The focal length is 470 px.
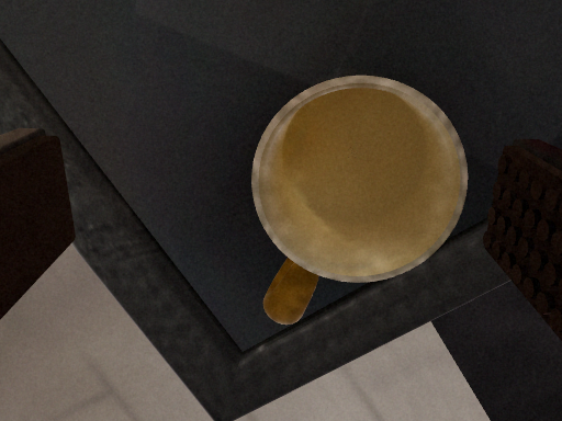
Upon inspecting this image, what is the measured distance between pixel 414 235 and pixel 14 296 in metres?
0.186

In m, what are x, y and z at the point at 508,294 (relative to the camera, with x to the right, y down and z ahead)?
(0.326, 0.120, 0.669)

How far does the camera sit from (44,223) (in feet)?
0.252

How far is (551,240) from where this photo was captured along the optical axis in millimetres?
64

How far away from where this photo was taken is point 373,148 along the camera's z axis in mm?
269

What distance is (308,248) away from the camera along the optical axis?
0.743ft

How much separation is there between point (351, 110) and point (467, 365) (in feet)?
1.929

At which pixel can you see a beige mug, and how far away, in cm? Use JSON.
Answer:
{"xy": [353, 138], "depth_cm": 26.9}

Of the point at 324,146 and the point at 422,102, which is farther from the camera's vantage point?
the point at 324,146

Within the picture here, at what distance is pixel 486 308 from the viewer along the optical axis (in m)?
0.680

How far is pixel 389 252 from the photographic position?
22.6 centimetres

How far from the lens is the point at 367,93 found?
0.849ft

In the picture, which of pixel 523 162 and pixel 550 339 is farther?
pixel 550 339

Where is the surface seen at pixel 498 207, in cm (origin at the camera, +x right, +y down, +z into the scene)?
(3.9, -0.1, 8.2)

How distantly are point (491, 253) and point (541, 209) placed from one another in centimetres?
1.8

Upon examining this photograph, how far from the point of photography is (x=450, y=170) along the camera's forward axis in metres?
0.203

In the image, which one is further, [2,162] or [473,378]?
[473,378]

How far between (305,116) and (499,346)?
1.932 ft
